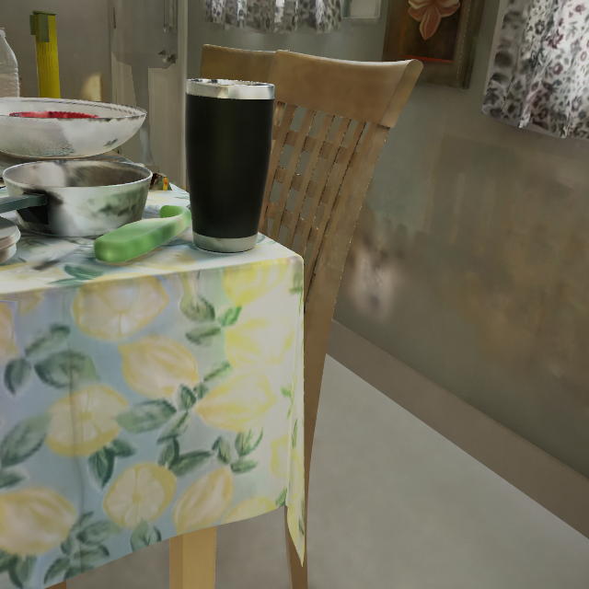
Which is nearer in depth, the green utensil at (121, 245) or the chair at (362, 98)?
The green utensil
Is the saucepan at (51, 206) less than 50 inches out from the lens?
Yep
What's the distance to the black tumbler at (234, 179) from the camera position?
~24.5 inches
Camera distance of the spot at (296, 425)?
~28.9 inches
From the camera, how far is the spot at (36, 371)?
~21.7 inches
